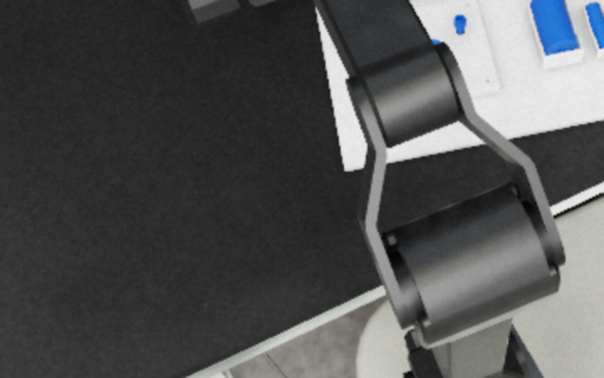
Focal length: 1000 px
Operator: Is the separation between the large blue cylinder @ <547, 4> and the camera under 90 in? Write 1 for yes and 0 for no.
Robot: 1
Operator: What distance is there between the spot at pixel <328, 351> and the large blue cylinder @ <547, 4>? Use inches. No need to be exact.
Robot: approximately 37 in
Operator: In three-dimensional space, how far apart are the spot at pixel <495, 304> and the spot at pixel <223, 147>? Use inches. No need to be exact.
Robot: approximately 21 in
Operator: Which would the camera see as farther away: the spot at pixel <234, 52> or the spot at pixel <328, 351>?
Robot: the spot at pixel <328, 351>
Operator: How far away from the viewer does the spot at pixel <197, 175> sit? Use inches. No need to be exact.
Robot: approximately 38 in
Operator: Compute the norm of the vector from the spot at pixel <252, 178> to the spot at pixel <514, 148>. Use inches. No need to be exact.
Robot: approximately 20 in
Operator: Which has the larger distance to the camera, the spot at pixel <252, 178> or the spot at pixel <514, 148>?
Robot: the spot at pixel <252, 178>
Operator: Give me the range from the camera to the spot at pixel <223, 147>. Use inches. No need to be exact.
Robot: approximately 38 in
